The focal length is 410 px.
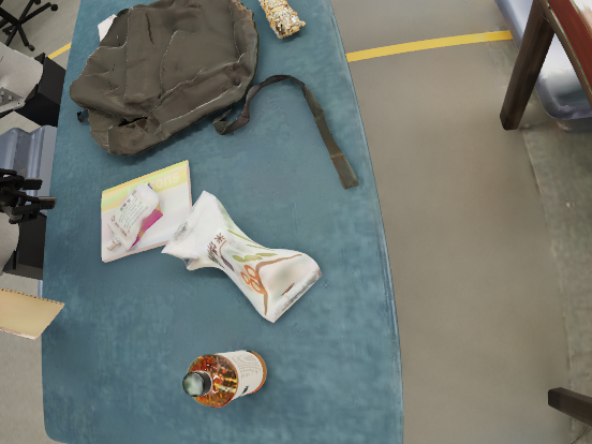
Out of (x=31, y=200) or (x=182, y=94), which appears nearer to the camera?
(x=31, y=200)

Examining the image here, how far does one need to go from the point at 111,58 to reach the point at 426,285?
1118 mm

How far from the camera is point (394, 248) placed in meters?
1.337

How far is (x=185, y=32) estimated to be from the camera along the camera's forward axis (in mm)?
789

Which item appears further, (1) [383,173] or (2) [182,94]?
(1) [383,173]

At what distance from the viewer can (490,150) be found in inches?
52.00

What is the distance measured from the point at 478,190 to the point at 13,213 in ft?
4.302

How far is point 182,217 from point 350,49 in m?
1.189

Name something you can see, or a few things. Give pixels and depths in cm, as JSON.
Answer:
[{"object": "backpack", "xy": [185, 77], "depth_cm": 76.7}, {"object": "tea bottle", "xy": [237, 370], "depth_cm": 48.6}, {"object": "white snack bag", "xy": [213, 246], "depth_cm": 59.7}]

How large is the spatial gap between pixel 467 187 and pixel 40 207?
124.5 cm

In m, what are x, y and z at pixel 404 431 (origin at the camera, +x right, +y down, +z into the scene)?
(0.369, 0.658, 1.171)

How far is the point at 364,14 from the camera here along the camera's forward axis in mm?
1596

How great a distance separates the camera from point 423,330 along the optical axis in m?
1.244

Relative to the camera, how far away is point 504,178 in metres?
1.285

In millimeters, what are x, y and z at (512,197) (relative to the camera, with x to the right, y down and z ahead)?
(734, -80, 1264)

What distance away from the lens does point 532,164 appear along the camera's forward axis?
1.267 meters

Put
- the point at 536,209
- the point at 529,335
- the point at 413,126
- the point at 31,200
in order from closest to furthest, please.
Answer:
the point at 31,200 < the point at 529,335 < the point at 536,209 < the point at 413,126

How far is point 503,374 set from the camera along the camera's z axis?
1135 mm
